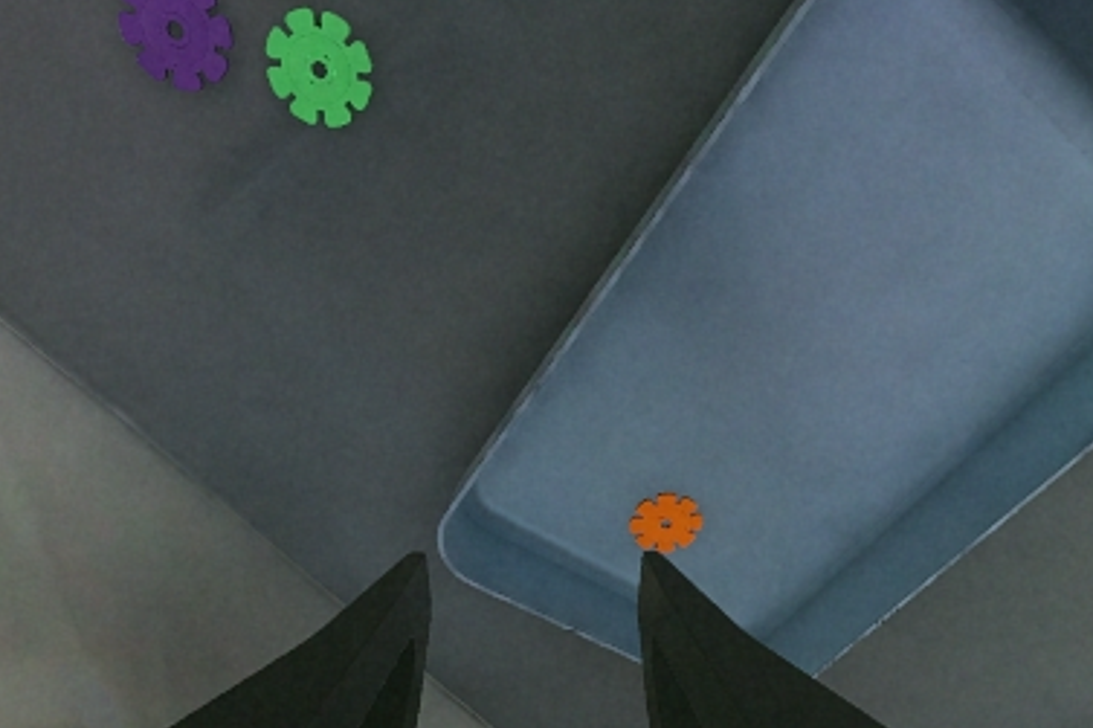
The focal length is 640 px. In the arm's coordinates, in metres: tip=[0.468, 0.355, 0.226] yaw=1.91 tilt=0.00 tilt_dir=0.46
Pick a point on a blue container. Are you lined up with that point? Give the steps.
Blue container: pixel (816, 393)
Spot straight below the gripper: (540, 316)
Error right in the image ≈ 0.111 m
Error up in the image ≈ -0.030 m
Image right, in the arm's axes = (cos(yaw), sin(yaw)) = (cos(1.91), sin(1.91)) = (-0.333, 0.943)
Image up, in the arm's axes = (-sin(yaw), cos(yaw)) = (-0.943, -0.333)
Move = error right · image right + error up · image up = 0.111 · (-0.333, 0.943) + (-0.030) · (-0.943, -0.333) = (-0.009, 0.115) m
Target = tip + move = (0.468, 0.355) + (-0.009, 0.115) = (0.459, 0.470) m
Length of the move = √((-0.009)² + 0.115²) = 0.115 m
Lined up (within 0.02 m)? 0.115 ≥ 0.02, so no
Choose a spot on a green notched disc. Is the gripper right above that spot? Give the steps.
Green notched disc: pixel (311, 94)
Spot straight below the gripper: (540, 316)
Error right in the image ≈ -0.073 m
Error up in the image ≈ 0.073 m
Image right, in the arm's axes = (cos(yaw), sin(yaw)) = (cos(1.91), sin(1.91)) = (-0.333, 0.943)
Image up, in the arm's axes = (-sin(yaw), cos(yaw)) = (-0.943, -0.333)
Move = error right · image right + error up · image up = -0.073 · (-0.333, 0.943) + 0.073 · (-0.943, -0.333) = (-0.045, -0.093) m
Target = tip + move = (0.468, 0.355) + (-0.045, -0.093) = (0.423, 0.262) m
Length of the move = √((-0.045)² + (-0.093)²) = 0.103 m
Lined up (within 0.02 m)? 0.103 ≥ 0.02, so no
